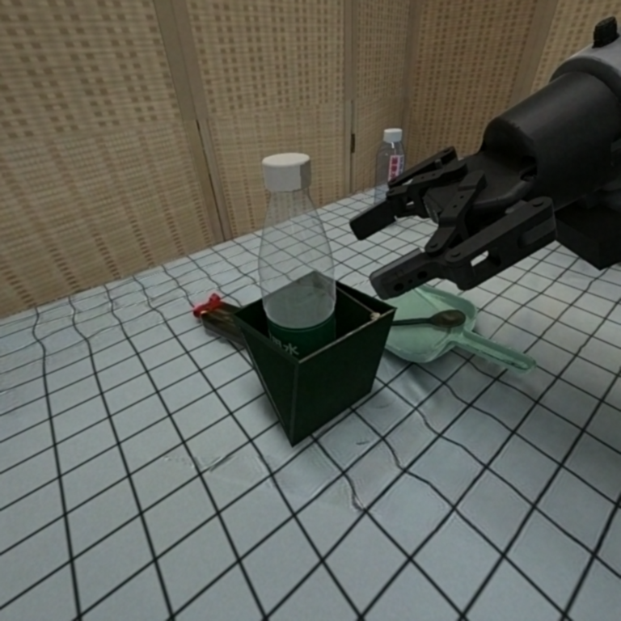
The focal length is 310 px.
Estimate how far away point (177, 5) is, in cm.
58.2
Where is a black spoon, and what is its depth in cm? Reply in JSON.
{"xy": [452, 314], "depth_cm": 41.0}
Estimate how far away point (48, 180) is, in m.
0.611
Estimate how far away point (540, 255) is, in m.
0.533
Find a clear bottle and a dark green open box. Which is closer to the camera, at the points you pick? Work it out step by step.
Clear bottle: at (288, 249), depth ≈ 21.4 cm
Dark green open box: at (348, 360), depth ≈ 26.7 cm
Depths: 21.4 < 26.7
Answer: clear bottle
